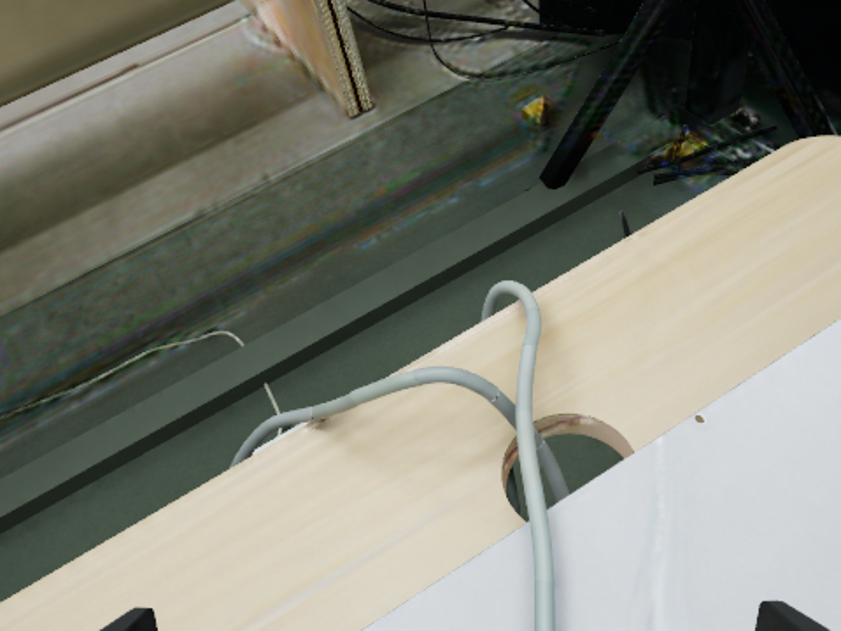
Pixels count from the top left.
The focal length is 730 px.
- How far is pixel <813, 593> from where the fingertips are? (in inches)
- Approximately 7.5 in
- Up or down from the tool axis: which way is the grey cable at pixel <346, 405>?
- Down
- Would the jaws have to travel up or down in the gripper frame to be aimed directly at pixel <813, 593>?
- Down
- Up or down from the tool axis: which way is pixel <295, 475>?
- Down
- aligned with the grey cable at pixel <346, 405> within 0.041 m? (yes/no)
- No
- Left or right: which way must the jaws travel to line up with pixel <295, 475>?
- Left
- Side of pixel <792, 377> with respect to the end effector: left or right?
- Right
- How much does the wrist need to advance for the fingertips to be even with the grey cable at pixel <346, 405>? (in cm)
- Approximately 20.5 cm
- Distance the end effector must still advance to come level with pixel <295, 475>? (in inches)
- Approximately 8.1 in
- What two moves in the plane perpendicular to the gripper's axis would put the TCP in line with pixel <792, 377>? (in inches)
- Right by 5.5 in, down by 1.7 in
